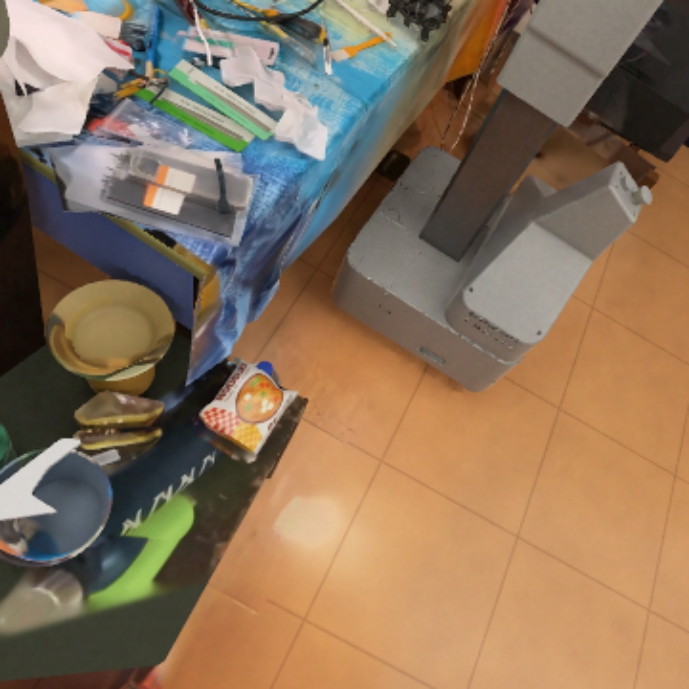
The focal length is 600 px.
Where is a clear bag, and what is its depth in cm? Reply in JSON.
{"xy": [133, 184], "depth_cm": 77.5}
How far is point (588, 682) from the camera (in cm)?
143.6
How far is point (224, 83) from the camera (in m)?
0.888
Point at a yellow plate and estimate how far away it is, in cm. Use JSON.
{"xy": [121, 343], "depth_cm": 84.1}
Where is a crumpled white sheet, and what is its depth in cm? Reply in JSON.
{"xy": [301, 123], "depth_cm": 88.1}
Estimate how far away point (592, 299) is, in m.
1.957
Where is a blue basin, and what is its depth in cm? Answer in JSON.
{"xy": [50, 492], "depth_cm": 85.5}
